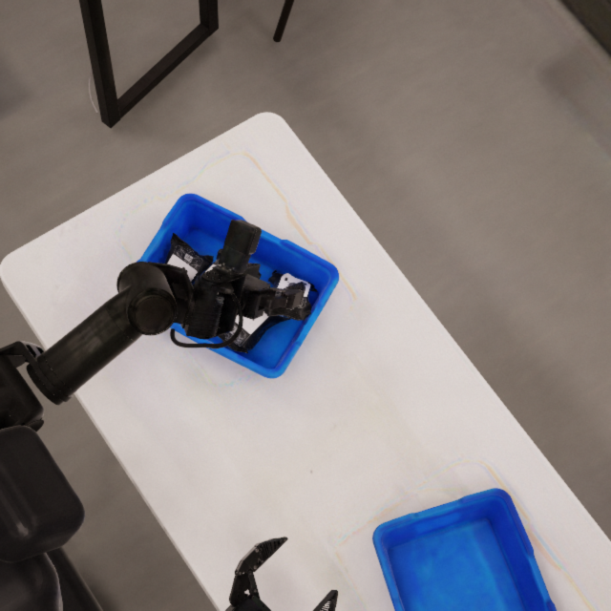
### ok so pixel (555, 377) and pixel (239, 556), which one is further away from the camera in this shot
pixel (555, 377)

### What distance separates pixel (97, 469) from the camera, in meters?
about 3.02 m

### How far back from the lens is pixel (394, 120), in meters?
about 3.41 m

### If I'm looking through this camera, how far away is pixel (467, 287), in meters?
about 3.23 m

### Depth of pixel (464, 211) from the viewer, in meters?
about 3.32 m

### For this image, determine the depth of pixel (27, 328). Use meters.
about 3.14 m

